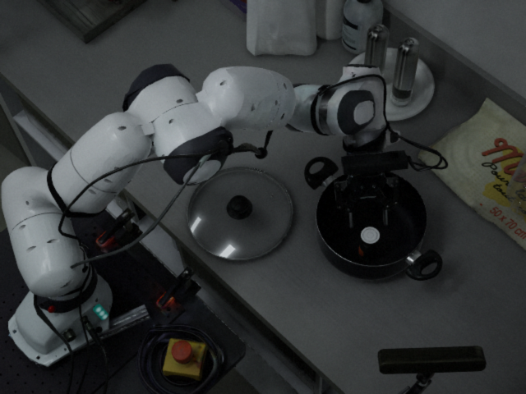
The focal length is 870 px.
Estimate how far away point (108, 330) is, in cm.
181.6
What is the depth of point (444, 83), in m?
2.19
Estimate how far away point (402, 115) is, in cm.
212.4
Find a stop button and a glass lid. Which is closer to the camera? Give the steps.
Stop button: at (180, 354), depth ≈ 171.6 cm
Glass lid: at (239, 219), depth ≈ 198.4 cm
Compare the depths: 171.6 < 198.4
Closer to the camera: stop button
